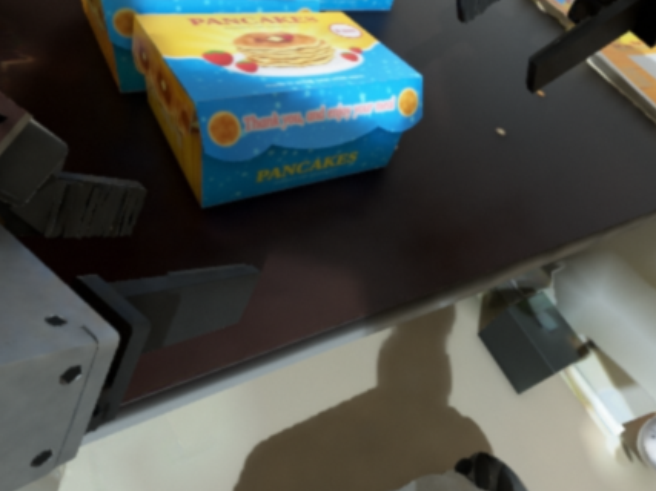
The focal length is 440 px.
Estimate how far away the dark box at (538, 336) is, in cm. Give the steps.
Real size ~ 19.5 cm
Edges: (497, 364), (565, 319)
Size in the image = sqrt((565 - 497)**2 + (364 - 319)**2) = 82 px
Distance = focal length * real size / size in the image = 440 * 19.5 / 82 = 104.6 cm
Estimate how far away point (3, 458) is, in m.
0.10
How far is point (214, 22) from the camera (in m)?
0.31
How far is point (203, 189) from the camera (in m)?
0.29
